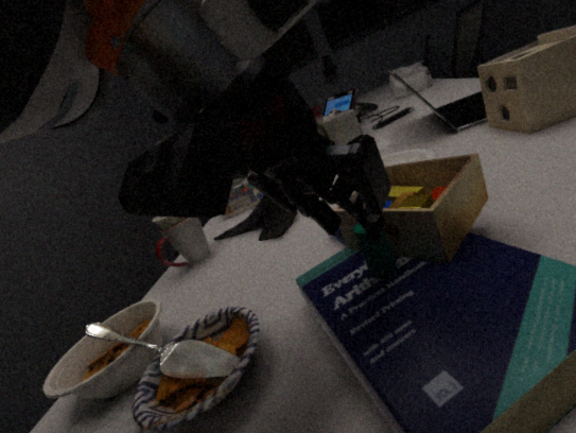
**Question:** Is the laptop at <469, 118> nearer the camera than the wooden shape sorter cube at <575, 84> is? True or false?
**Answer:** false

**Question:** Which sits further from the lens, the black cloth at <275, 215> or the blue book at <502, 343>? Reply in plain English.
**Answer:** The black cloth.

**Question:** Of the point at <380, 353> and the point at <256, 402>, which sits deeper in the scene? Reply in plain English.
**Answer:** The point at <256, 402>, by depth.

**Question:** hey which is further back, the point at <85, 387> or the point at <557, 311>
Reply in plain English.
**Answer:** The farther one is the point at <85, 387>.

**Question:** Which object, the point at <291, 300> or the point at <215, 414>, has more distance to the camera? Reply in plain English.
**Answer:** Looks like the point at <291, 300>.

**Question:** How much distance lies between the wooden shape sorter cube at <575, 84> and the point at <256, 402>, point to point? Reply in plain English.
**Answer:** I'd say 72.7 centimeters.

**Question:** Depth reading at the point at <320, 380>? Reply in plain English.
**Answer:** The camera is 27.5 centimeters from the point at <320, 380>.

